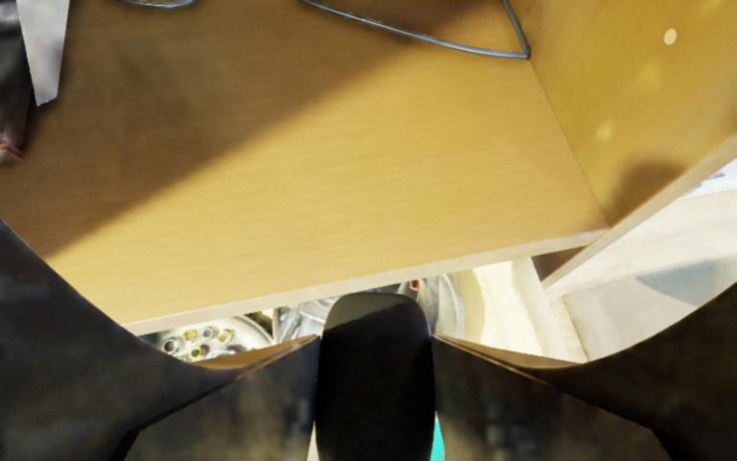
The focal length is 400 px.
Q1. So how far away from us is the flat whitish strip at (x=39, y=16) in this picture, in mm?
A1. Approx. 232mm.

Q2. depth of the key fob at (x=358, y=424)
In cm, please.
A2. Approx. 10.0cm.

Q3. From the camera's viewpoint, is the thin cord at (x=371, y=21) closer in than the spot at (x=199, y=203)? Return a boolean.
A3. False

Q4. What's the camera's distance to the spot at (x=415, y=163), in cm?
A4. Approx. 19.9cm.

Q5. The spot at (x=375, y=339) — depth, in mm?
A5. Approx. 112mm.

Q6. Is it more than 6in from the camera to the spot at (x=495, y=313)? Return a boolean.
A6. True

